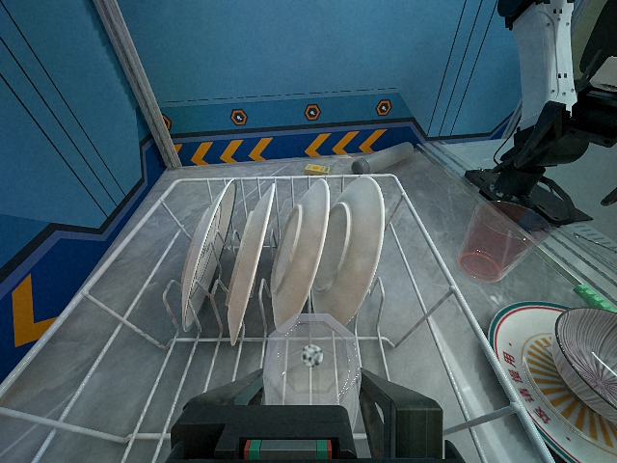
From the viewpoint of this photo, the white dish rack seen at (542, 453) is 13 cm away.
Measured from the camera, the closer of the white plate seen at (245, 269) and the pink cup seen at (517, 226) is the white plate.
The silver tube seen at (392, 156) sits 59 cm from the camera.
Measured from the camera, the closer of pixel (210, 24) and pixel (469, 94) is pixel (210, 24).
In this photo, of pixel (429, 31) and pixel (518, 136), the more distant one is pixel (429, 31).
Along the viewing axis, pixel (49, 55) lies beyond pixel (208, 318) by 6 cm.
